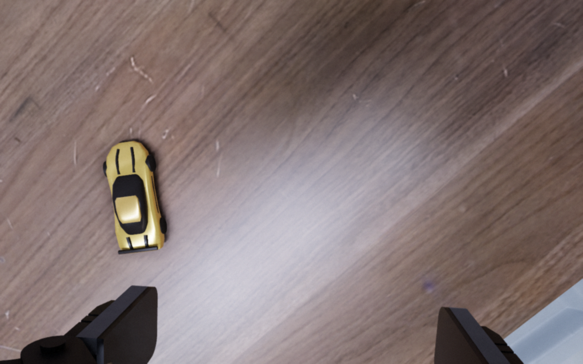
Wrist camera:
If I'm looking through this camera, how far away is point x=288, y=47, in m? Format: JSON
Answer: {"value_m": 0.30}
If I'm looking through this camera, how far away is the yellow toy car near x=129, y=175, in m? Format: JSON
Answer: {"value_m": 0.30}
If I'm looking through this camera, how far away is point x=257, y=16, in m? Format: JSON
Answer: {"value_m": 0.30}
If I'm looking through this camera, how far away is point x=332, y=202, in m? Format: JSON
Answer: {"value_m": 0.31}
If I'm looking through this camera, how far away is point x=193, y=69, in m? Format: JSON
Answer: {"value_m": 0.30}
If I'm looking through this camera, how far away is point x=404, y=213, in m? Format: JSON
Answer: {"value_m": 0.31}
